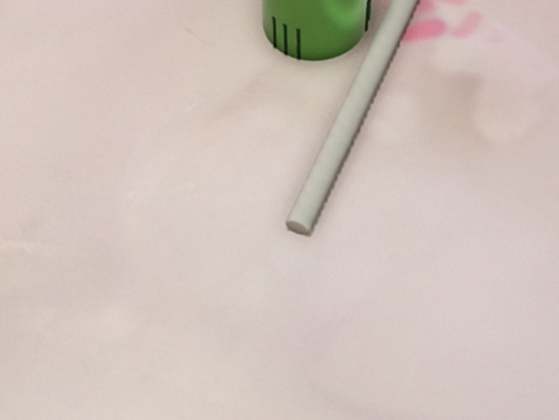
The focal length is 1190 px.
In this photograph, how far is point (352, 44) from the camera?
0.398m

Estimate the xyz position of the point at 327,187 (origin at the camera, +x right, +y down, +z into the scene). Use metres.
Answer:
(0.015, -0.007, 0.366)

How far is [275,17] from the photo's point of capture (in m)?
0.387

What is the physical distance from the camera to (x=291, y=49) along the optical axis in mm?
395

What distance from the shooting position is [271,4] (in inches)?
15.11

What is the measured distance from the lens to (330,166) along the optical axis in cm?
36.8

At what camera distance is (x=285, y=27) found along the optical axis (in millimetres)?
386

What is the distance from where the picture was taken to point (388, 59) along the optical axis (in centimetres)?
39.1

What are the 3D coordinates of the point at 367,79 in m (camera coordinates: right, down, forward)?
(0.028, -0.042, 0.384)

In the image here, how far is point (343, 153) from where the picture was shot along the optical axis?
0.372 meters
